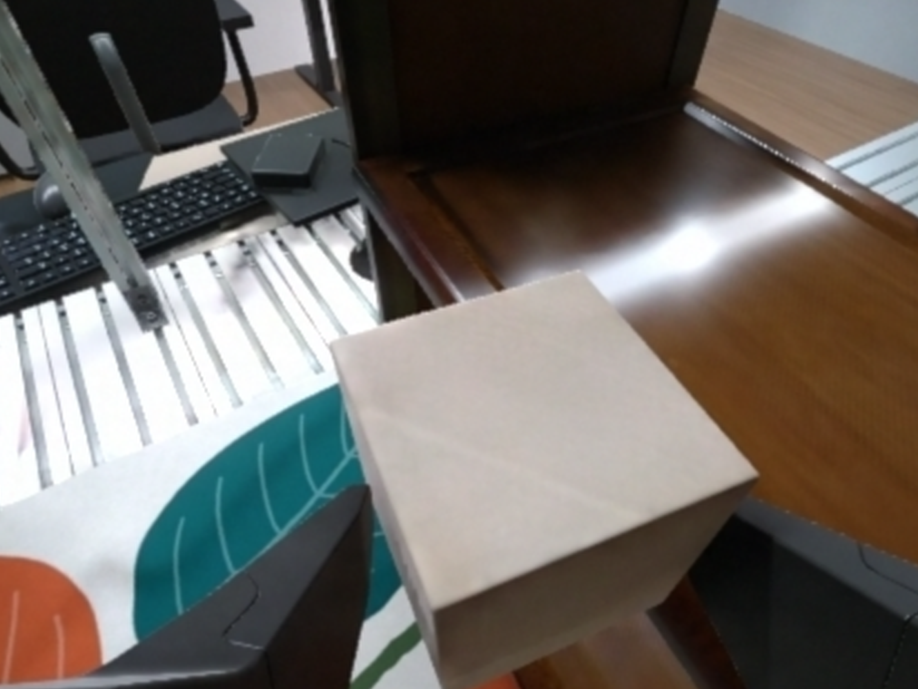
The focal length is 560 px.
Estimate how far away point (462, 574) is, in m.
0.069
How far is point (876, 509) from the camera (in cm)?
14.5
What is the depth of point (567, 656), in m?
0.361
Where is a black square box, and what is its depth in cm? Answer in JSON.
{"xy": [279, 152], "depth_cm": 72.7}
